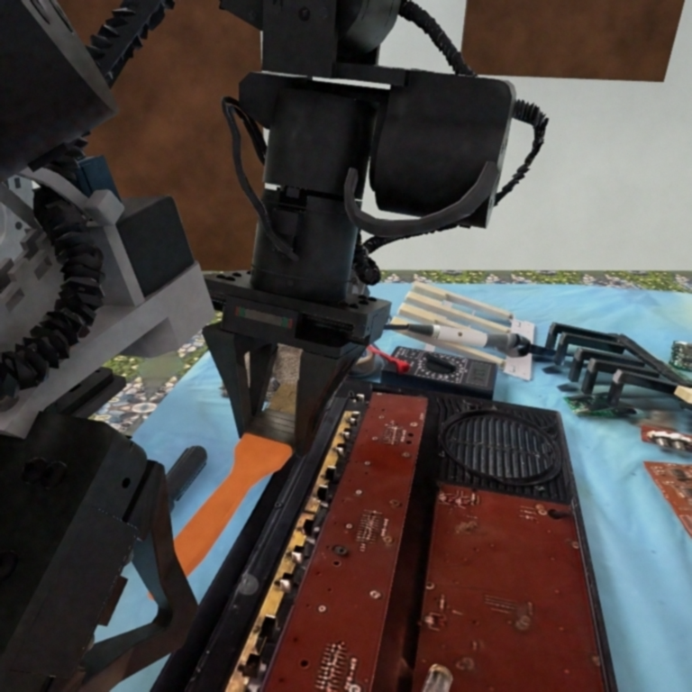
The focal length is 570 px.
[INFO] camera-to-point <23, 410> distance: 130mm
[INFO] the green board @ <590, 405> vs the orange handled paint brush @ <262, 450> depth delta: 235mm
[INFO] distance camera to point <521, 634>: 332mm
